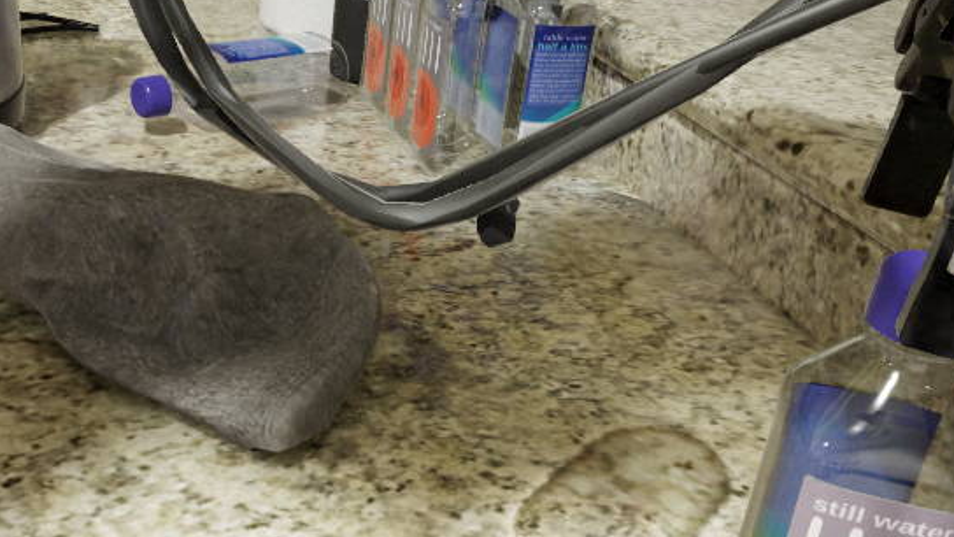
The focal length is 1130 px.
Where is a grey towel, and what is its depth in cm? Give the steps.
Position in the image: (253, 311)
Edges: (91, 371), (193, 175)
Apparent span = √((193 - 91)² + (371 - 175)²) = 221 px
Real span ≈ 10.9 cm
Distance = focal length · real span / apparent span = 1130 · 10.9 / 221 = 55.7 cm
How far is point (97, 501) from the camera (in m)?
0.473
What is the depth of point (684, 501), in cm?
51.3
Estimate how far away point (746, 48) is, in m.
0.178
